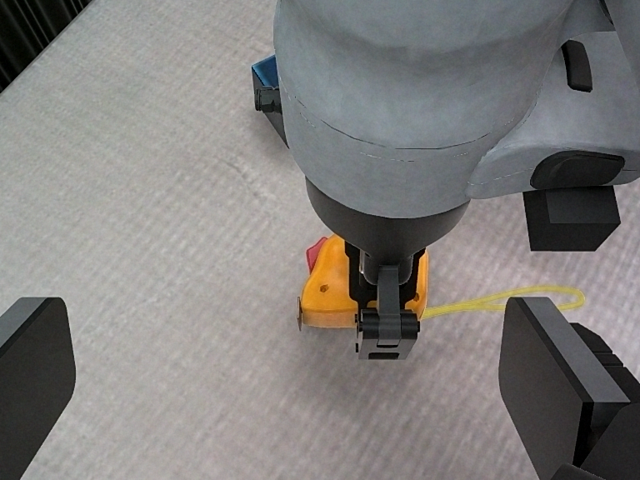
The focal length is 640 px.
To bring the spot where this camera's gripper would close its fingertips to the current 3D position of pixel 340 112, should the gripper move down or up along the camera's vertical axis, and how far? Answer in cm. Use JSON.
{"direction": "up", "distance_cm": 5.4}

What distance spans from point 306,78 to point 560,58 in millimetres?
93

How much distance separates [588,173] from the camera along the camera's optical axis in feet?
0.73

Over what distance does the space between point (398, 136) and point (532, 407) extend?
0.10 m

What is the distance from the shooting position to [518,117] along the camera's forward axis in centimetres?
19.5

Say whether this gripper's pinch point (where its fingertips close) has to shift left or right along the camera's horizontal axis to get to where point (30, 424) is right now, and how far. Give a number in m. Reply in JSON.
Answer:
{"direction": "left", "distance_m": 0.043}

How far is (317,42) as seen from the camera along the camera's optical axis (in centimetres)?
16.9

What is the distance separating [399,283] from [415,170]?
4.06 inches

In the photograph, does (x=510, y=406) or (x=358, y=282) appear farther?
(x=358, y=282)

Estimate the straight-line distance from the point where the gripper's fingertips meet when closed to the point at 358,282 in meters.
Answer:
0.19

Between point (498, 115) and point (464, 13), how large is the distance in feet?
0.17

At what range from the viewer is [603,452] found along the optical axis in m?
0.08

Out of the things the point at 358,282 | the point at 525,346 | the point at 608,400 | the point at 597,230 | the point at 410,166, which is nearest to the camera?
the point at 608,400

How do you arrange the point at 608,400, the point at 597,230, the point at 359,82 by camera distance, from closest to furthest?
the point at 608,400, the point at 359,82, the point at 597,230

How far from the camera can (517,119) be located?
0.20 meters

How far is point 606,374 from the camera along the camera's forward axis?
9.4 centimetres

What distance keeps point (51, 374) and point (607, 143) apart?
0.18 metres

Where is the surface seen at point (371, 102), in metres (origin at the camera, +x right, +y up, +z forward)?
(0.014, 0.038, 0.176)

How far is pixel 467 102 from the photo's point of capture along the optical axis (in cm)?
17.4

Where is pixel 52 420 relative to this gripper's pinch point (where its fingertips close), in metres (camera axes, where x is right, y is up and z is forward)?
(-0.043, -0.016, -0.014)

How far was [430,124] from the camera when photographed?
0.585 ft

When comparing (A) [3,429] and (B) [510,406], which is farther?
(B) [510,406]

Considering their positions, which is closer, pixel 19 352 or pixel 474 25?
pixel 19 352

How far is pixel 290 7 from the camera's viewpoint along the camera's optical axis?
0.17 m

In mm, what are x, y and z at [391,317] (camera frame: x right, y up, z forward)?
(31, -34, 281)

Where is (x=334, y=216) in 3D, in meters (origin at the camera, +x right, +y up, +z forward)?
(0.006, 0.010, 0.261)

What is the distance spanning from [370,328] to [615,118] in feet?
0.42
